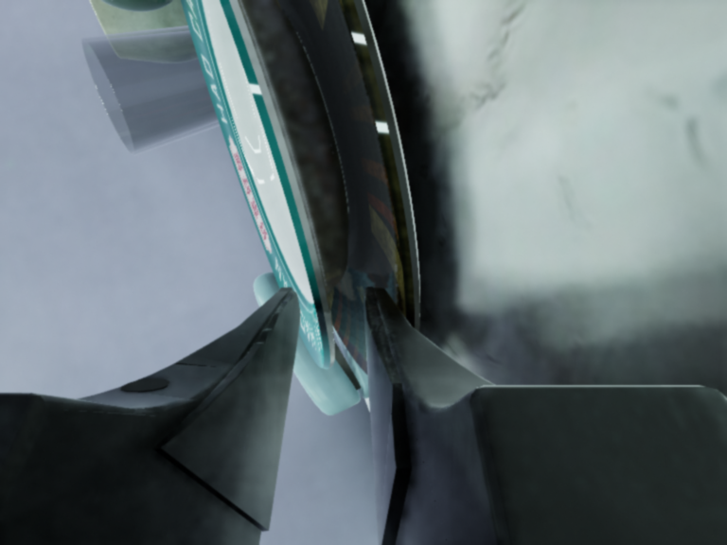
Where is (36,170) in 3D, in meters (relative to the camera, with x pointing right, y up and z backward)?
(-0.284, 0.088, -0.395)

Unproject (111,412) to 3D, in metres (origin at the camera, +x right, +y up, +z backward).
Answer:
(-0.025, -0.014, -0.045)

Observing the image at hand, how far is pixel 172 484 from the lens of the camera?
60 mm

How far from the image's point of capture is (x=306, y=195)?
0.14 meters

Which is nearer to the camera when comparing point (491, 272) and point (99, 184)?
point (491, 272)

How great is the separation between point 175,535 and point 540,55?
0.291 feet

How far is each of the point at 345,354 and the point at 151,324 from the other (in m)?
0.20

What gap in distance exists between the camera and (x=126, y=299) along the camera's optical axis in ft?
1.30

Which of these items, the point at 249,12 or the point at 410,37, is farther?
the point at 249,12

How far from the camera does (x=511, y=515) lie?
3.1 cm

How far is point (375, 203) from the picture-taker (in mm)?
144

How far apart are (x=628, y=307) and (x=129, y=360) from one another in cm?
40.7

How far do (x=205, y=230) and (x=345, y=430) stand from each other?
22.2cm

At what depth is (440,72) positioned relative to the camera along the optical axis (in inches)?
3.95

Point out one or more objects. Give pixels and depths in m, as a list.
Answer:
- teal-rimmed white plate (270, 97): 0.109 m

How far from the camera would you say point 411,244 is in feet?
0.36

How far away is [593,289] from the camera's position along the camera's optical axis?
0.257 ft

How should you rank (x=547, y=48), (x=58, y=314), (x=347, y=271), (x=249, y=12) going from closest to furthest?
(x=547, y=48) → (x=249, y=12) → (x=347, y=271) → (x=58, y=314)
